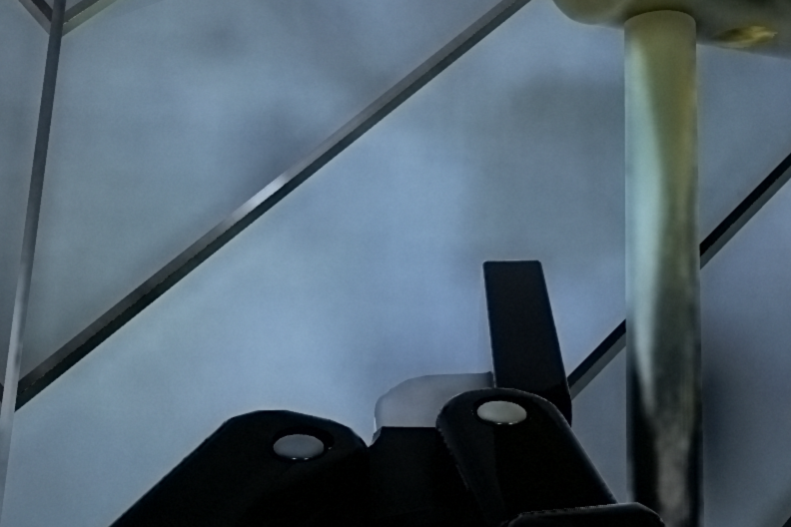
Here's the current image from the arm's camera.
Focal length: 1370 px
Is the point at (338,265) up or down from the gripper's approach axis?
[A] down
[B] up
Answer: A
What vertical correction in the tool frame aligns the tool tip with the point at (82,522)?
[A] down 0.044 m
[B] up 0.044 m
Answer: A
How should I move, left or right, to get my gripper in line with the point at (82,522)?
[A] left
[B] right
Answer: A
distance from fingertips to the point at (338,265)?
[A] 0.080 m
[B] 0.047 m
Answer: A
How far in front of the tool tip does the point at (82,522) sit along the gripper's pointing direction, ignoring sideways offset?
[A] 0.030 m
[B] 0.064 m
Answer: A
